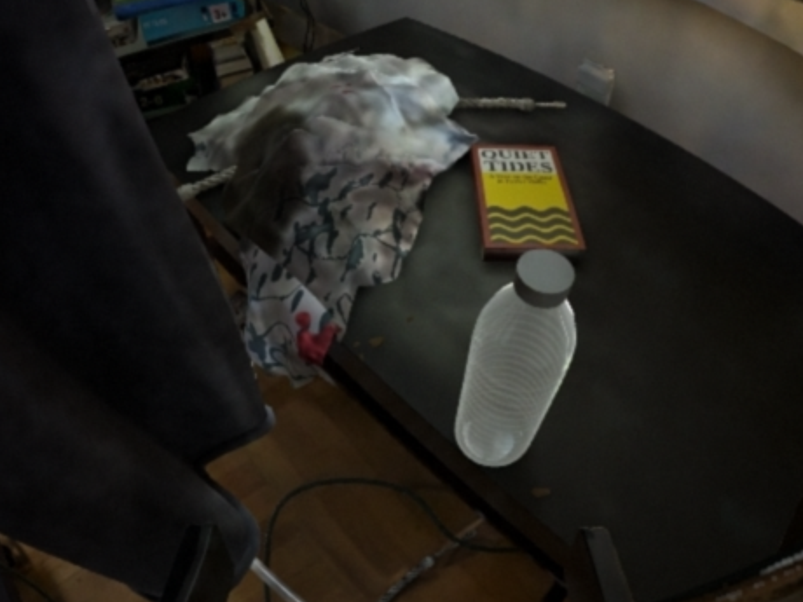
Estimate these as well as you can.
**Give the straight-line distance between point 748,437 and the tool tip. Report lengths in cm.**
42 cm

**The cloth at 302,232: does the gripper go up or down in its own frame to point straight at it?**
down

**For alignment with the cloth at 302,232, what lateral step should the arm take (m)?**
left 0.11 m

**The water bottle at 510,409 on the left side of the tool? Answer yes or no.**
no

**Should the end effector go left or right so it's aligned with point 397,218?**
left

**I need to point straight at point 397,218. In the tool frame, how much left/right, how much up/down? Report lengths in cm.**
left 1 cm, down 6 cm

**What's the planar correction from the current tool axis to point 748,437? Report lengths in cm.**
right 31 cm, down 19 cm

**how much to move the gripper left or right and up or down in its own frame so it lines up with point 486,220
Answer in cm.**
right 8 cm, down 7 cm

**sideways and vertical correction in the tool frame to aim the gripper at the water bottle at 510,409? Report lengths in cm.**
right 6 cm, down 9 cm

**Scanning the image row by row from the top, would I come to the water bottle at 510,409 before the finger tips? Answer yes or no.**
yes

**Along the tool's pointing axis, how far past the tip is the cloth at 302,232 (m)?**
0.40 m

